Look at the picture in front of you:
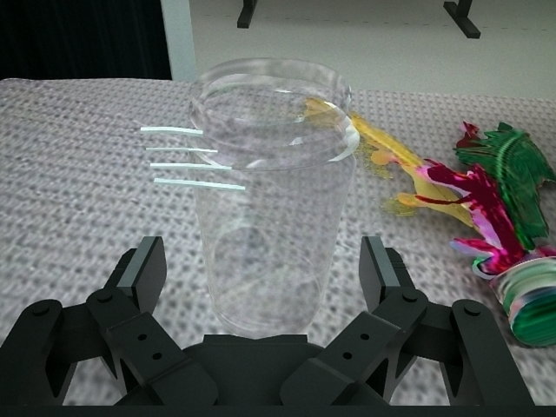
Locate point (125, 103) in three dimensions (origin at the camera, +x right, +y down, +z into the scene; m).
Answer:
(-0.133, -0.091, 0.372)

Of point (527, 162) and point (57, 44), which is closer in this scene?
point (527, 162)

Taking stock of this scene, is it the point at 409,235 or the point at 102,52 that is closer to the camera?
the point at 409,235

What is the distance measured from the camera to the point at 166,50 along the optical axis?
0.62 m

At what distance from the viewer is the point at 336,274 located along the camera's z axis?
0.762 ft

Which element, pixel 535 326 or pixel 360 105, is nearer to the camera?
pixel 535 326

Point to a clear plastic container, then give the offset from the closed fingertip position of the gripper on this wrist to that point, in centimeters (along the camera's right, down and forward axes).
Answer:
(244, 147), offset (-0.3, -3.5, -6.4)

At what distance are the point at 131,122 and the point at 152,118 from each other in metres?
0.02

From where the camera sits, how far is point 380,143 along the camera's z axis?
314mm

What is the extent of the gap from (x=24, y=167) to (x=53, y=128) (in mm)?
53

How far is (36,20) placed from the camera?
1.533ft

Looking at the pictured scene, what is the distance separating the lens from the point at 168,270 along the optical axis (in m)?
0.23

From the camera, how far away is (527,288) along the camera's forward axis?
187 millimetres

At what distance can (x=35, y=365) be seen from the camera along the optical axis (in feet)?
0.38

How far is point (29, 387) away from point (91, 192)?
18.6 cm

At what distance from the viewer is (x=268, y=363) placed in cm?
11.8

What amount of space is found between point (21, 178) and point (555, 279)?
316 millimetres

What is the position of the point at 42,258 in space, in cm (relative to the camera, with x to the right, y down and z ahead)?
(-13.0, 2.8, 23.6)
